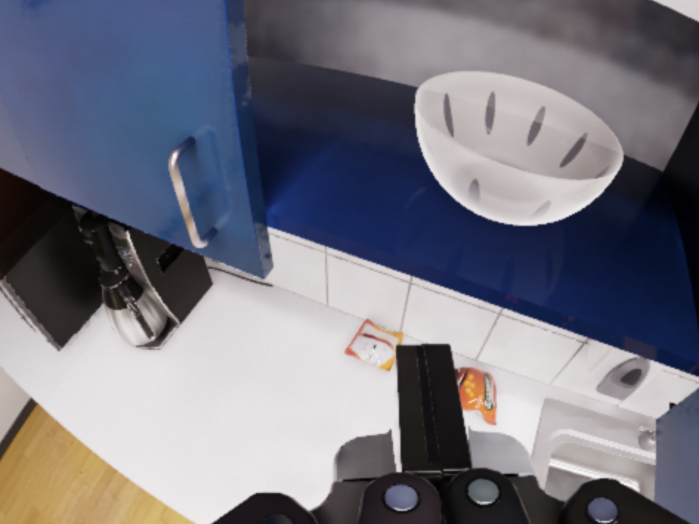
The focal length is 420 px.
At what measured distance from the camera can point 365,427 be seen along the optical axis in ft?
2.883

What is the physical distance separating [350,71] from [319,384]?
674 millimetres

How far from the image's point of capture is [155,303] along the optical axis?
97.7cm

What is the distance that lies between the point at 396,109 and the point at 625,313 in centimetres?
36.4

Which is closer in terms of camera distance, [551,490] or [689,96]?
[689,96]

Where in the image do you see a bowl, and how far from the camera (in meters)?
[466,139], 0.439 meters

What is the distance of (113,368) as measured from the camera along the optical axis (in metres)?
0.947

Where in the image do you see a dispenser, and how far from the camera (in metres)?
(619, 383), 0.668 metres

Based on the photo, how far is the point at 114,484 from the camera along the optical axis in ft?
4.843

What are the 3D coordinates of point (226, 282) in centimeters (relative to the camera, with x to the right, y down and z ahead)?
(-34.2, 5.6, 114.4)

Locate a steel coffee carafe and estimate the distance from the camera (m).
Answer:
(142,321), 0.876 m

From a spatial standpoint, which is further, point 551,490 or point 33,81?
point 551,490

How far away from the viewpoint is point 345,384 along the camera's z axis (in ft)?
3.115

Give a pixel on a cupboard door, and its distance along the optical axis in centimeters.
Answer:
(136, 124), 33.5 centimeters

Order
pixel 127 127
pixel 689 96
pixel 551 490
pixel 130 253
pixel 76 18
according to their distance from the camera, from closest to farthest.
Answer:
1. pixel 76 18
2. pixel 127 127
3. pixel 689 96
4. pixel 130 253
5. pixel 551 490

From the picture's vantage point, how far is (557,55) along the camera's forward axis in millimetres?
446

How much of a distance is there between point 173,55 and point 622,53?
0.494 m

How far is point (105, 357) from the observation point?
0.965m

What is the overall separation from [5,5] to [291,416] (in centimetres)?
89.7

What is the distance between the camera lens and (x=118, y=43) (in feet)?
0.902

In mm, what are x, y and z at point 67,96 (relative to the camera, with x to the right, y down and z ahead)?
(-295, -171, 349)
